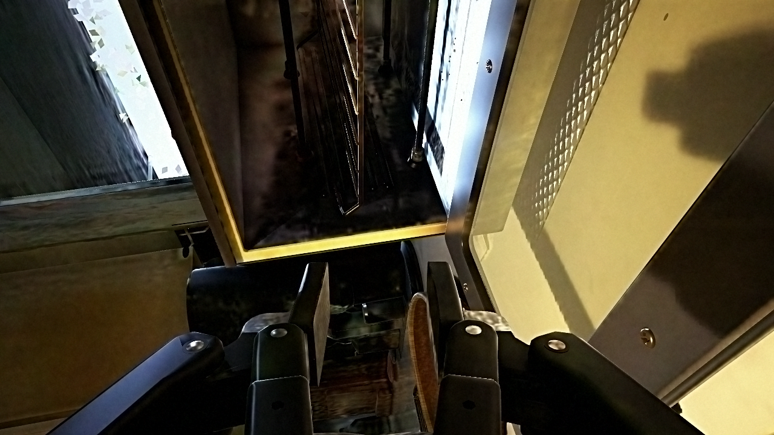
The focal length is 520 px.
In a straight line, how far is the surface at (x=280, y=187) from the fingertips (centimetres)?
That's about 28.0 centimetres.
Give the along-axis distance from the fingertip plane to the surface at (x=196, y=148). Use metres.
About 0.148 metres, forward only.
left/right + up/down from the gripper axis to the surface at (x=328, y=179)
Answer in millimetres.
Move 48 millimetres left and 51 millimetres down.
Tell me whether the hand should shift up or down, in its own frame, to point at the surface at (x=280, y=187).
It's down in the gripper's frame.
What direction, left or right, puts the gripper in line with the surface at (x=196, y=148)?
I'm going with left.
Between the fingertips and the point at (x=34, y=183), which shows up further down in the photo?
The fingertips are further down in the photo.
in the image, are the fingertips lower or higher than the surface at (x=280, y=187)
The fingertips are lower in the image.
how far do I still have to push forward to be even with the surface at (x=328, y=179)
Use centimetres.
Looks like 27.0 centimetres.
